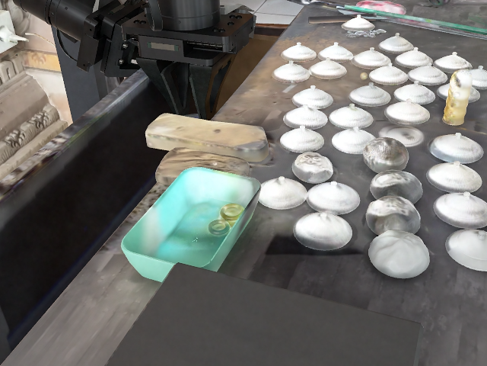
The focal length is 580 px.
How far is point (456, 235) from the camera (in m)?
0.292
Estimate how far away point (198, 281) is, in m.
0.228
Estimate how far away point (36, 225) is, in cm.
41.4
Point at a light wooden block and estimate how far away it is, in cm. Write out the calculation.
Position in the image: (256, 139)
Opposite edges: (146, 128), (268, 146)
Size in pixels = √((268 − 146)² + (146 − 128)²) = 123 px
Real size ≈ 8.2 cm
Distance from the camera = focal length × real size ÷ size in pixels = 580 × 8.2 ÷ 123 = 38.7 cm
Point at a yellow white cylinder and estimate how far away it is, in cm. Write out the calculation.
Position in the image: (451, 113)
Opposite edges: (451, 124), (463, 70)
Size in pixels = √((463 − 451)² + (124 − 70)²) = 55 px
Real size ≈ 3.7 cm
Distance from the camera = focal length × real size ÷ size in pixels = 580 × 3.7 ÷ 55 = 39.0 cm
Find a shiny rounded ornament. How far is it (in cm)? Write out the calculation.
Position in the image: (389, 153)
Opposite edges: (363, 156), (407, 152)
Size in pixels = √((407 − 363)² + (156 − 152)²) = 44 px
Real size ≈ 2.5 cm
Distance from the camera = focal length × real size ÷ size in pixels = 580 × 2.5 ÷ 44 = 33.0 cm
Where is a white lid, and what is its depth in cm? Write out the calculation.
Position in the image: (443, 150)
Opposite edges: (428, 148), (482, 148)
Size in pixels = 482 − 428 = 54 px
Real size ≈ 3.2 cm
Distance from the camera = focal length × real size ÷ size in pixels = 580 × 3.2 ÷ 54 = 34.4 cm
